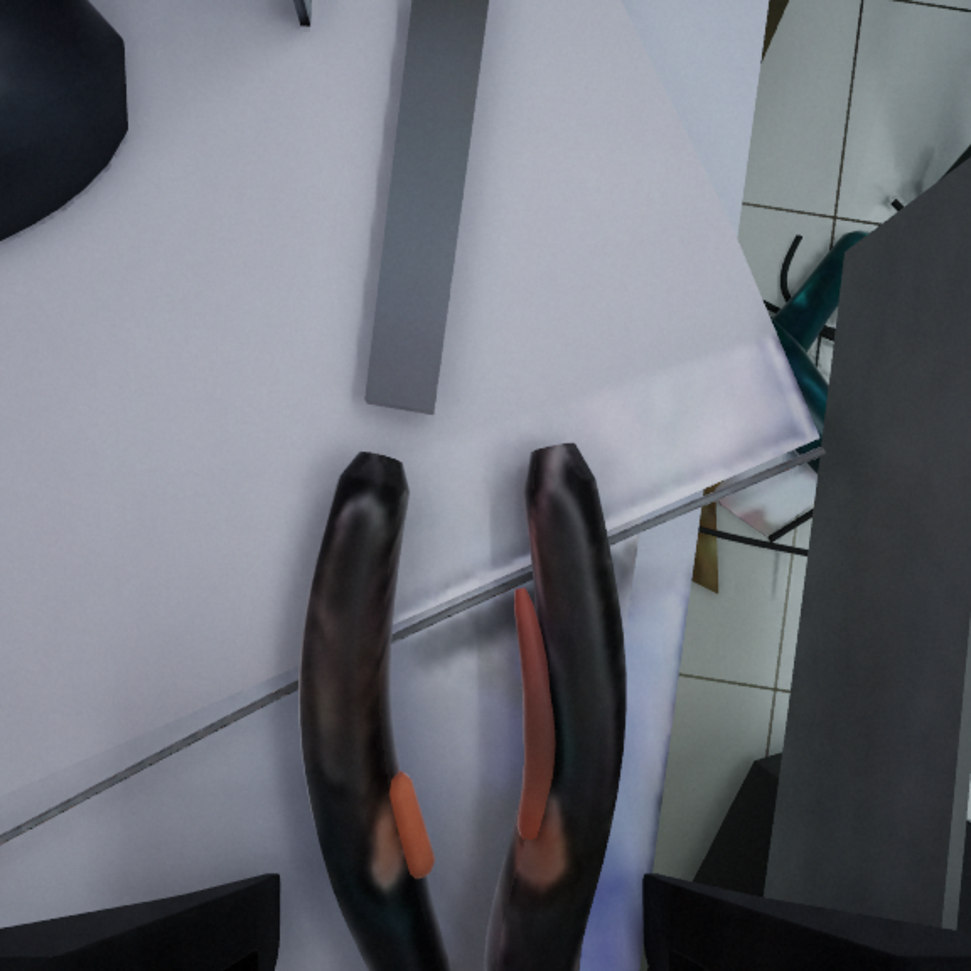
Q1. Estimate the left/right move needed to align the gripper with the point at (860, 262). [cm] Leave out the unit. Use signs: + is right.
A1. 8.5

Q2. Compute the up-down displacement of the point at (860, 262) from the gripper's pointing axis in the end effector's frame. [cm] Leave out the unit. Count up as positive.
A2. 12.8

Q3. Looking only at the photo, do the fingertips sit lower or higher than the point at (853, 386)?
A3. lower

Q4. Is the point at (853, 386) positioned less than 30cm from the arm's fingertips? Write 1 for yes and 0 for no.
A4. 1

